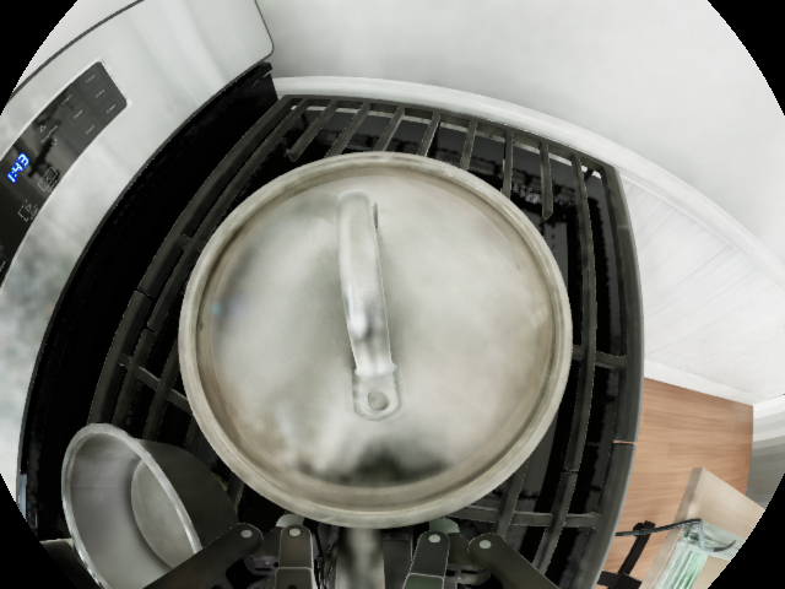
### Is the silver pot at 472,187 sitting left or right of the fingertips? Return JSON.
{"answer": "right"}

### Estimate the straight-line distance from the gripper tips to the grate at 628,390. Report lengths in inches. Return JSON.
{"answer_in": 9.3}

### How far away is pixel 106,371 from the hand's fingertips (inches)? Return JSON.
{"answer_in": 11.8}

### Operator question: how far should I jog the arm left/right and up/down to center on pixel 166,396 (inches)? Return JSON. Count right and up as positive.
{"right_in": -7.5, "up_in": 0.3}

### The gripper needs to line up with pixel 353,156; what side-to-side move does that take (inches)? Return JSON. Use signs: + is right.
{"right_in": -0.5}

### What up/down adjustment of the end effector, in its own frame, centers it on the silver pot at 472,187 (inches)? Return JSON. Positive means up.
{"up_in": 6.4}

